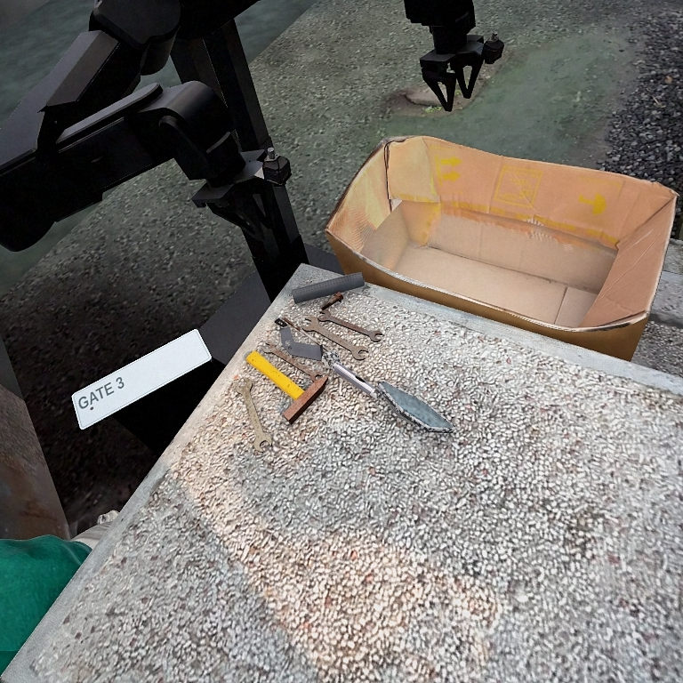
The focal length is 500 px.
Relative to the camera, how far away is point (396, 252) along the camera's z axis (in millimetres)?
1203

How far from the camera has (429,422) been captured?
2.238ft

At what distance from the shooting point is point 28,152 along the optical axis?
0.59 metres

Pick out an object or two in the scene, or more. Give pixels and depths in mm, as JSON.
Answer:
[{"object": "yellow handled hammer", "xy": [318, 387], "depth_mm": 762}, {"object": "rusty wrench", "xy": [352, 348], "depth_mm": 809}, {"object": "dark grey metal bracket", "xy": [312, 349], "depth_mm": 818}, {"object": "dark grey handle grip", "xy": [333, 284], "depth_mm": 866}]

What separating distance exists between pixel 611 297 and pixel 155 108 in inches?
28.99

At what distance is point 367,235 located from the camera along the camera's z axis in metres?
1.05

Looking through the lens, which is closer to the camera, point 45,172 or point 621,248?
point 45,172

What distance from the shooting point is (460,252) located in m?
1.19

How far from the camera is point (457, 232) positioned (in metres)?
1.16

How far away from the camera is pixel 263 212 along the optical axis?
1.34m

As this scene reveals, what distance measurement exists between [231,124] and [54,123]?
23.5 cm

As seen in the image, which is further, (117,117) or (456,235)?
(456,235)

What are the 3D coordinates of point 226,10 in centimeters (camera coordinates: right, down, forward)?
(-19.9, -57.3, 85.8)

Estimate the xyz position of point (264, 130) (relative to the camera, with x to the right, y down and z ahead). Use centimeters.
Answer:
(-19.0, -52.2, 122.5)

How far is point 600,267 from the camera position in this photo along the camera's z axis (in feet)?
3.38

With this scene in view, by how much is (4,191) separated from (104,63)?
9.56 inches

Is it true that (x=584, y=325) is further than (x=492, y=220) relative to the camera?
No

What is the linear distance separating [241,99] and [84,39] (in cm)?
44.8
